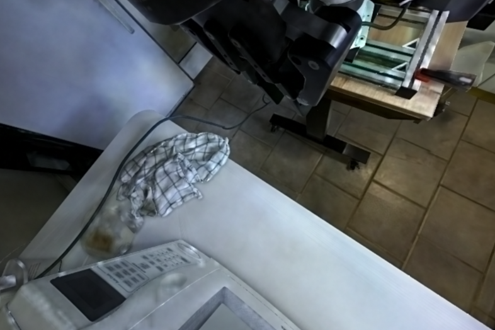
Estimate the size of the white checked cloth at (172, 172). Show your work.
True size ≈ 36.5 cm
Edges: (117, 200), (229, 145)
Apparent size = sqrt((229 - 117)^2 + (200 - 145)^2) = 125 px
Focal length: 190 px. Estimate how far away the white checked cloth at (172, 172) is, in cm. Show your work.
Depth = focal length * true size / apparent size = 190 * 36.5 / 125 = 55.5 cm
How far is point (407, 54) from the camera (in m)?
0.50
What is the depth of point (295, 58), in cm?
9.3
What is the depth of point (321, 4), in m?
0.42
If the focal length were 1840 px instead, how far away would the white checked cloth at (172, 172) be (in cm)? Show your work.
Depth = focal length * true size / apparent size = 1840 * 36.5 / 125 = 537.3 cm
